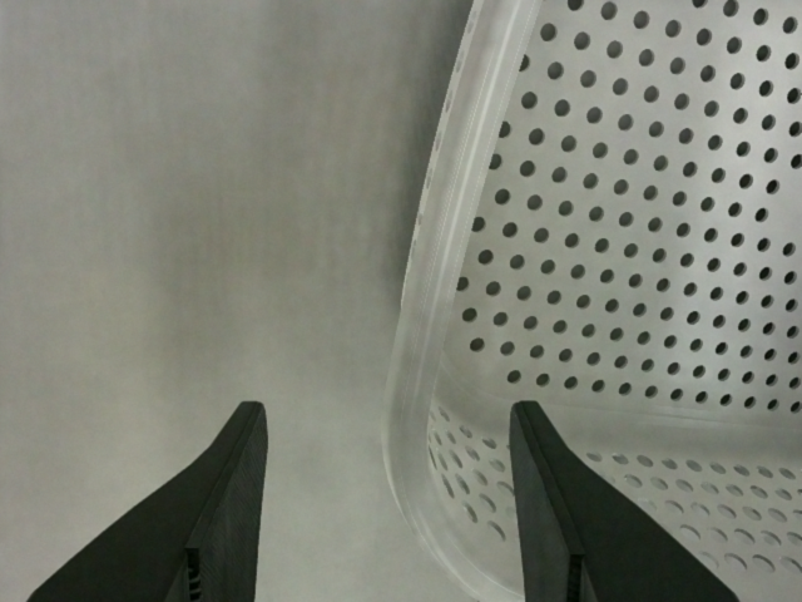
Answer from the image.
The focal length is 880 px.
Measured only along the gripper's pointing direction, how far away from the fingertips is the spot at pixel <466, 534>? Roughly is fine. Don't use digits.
one inch
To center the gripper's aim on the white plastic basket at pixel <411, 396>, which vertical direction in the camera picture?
up
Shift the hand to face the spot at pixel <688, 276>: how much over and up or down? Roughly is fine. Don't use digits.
four inches to the right, zero inches up
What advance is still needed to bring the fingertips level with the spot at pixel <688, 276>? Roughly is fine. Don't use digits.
five inches
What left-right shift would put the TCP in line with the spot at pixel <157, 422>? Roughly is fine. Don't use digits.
three inches to the left
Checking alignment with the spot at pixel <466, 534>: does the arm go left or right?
right
